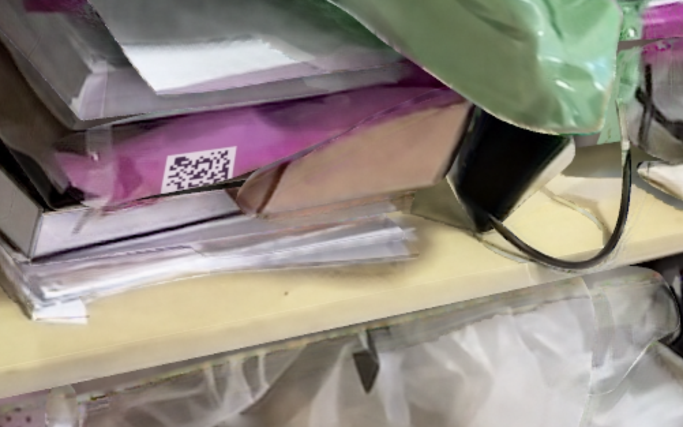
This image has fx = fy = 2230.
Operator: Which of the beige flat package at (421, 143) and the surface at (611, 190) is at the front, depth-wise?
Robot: The beige flat package at (421, 143).
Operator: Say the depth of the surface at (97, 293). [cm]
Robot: 103.4 cm.
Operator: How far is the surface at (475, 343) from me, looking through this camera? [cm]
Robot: 119.4 cm.
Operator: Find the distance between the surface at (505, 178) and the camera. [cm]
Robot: 113.9 cm.
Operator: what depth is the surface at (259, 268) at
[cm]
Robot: 108.5 cm.
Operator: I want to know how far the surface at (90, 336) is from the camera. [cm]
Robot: 100.6 cm.
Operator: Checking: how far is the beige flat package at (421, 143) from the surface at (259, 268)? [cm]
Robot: 9.9 cm.
